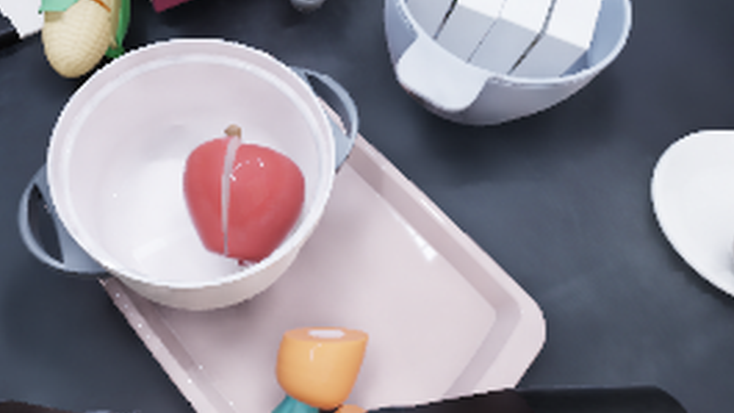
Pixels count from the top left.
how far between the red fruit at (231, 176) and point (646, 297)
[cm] about 21 centimetres
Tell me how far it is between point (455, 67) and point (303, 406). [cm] about 17 centimetres
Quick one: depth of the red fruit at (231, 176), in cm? about 20 centimetres
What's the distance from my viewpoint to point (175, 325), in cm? about 22 centimetres
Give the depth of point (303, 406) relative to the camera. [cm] about 20 centimetres
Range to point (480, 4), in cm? about 27 centimetres
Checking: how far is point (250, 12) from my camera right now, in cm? about 31 centimetres
